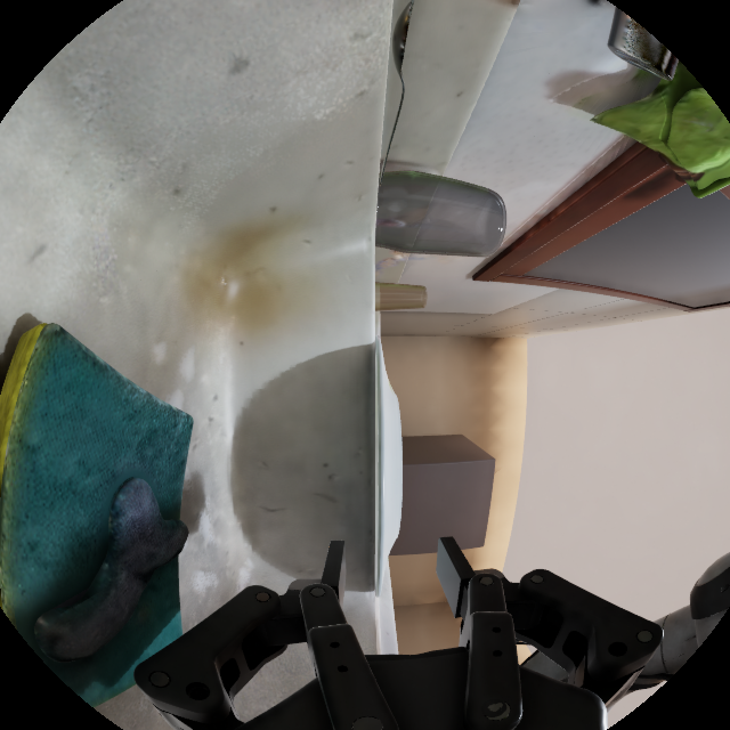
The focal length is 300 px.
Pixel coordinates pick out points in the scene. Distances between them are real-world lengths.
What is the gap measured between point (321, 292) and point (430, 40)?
0.630ft

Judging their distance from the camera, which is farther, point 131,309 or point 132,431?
point 131,309

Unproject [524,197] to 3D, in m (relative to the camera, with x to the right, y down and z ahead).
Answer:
(0.210, -0.220, 0.317)

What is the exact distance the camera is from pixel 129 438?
72mm

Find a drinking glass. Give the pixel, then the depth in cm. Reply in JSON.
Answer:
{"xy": [391, 299], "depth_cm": 62.9}

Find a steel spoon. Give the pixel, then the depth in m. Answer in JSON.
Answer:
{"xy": [399, 32], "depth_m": 0.072}

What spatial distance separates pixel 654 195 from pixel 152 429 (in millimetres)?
512

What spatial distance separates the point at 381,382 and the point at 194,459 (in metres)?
0.121

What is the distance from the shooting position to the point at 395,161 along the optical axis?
0.243 meters

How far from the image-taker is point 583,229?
1.170ft

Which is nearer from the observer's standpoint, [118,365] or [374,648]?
[118,365]

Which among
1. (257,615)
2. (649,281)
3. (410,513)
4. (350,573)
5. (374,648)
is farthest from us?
(410,513)

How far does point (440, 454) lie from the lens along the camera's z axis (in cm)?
186.1

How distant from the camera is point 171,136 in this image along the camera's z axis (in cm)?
6.4

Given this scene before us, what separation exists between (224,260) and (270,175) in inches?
2.69

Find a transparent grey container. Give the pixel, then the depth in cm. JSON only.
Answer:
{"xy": [424, 205], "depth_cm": 22.2}

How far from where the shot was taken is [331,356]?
0.687ft

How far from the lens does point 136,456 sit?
0.243 ft

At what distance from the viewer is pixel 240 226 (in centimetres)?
14.0

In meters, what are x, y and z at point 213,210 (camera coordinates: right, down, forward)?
(-0.070, -0.072, 0.116)
